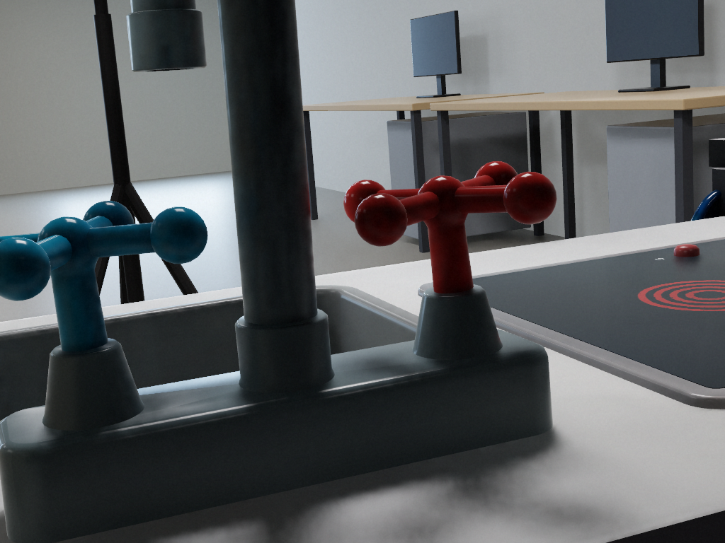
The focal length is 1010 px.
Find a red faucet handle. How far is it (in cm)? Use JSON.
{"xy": [449, 257], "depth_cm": 24.1}
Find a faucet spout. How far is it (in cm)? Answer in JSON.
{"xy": [282, 268], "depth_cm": 22.2}
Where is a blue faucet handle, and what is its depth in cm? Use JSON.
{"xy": [185, 235], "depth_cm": 20.4}
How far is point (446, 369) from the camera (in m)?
0.234
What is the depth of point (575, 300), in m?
0.366
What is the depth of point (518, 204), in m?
0.223
